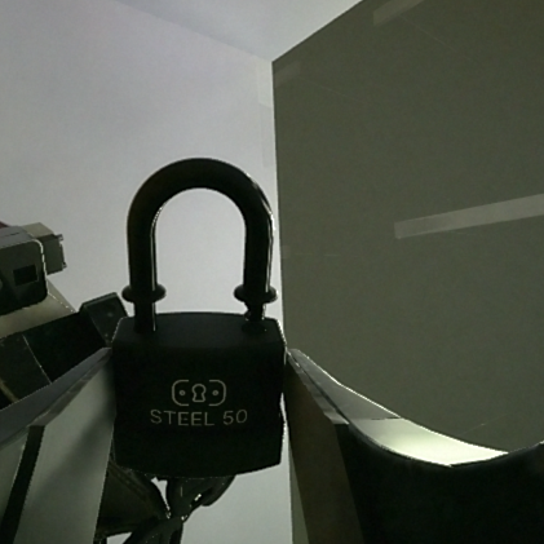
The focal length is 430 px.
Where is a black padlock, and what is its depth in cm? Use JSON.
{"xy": [204, 377], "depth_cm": 12.8}
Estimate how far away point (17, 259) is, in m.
0.234
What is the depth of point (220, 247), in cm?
83.3
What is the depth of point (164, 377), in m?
0.129
